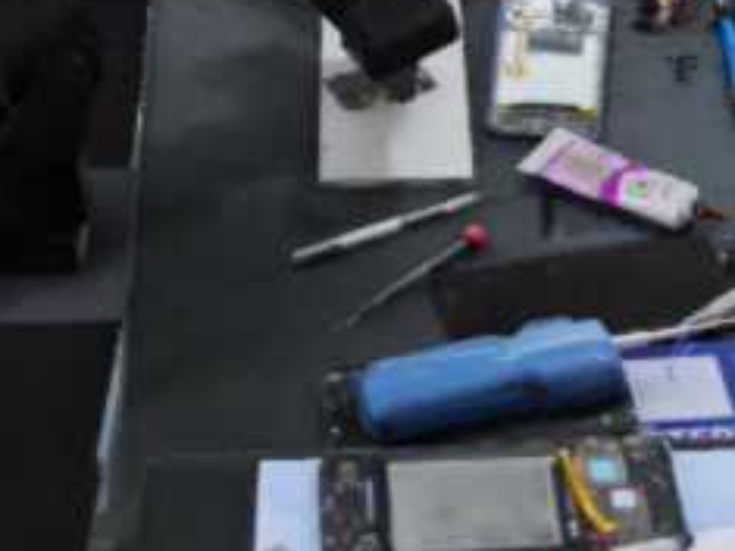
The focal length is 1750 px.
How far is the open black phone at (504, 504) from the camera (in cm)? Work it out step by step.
Physical size ~ 16.5 cm
Edges: (319, 515), (678, 495)
Apparent size = sqrt((678 - 319)**2 + (515 - 495)**2) = 360 px
Depth = focal length * physical size / apparent size = 1750 * 16.5 / 360 = 80.2 cm
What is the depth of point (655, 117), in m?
1.141
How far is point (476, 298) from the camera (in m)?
0.997
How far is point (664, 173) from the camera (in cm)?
109.9
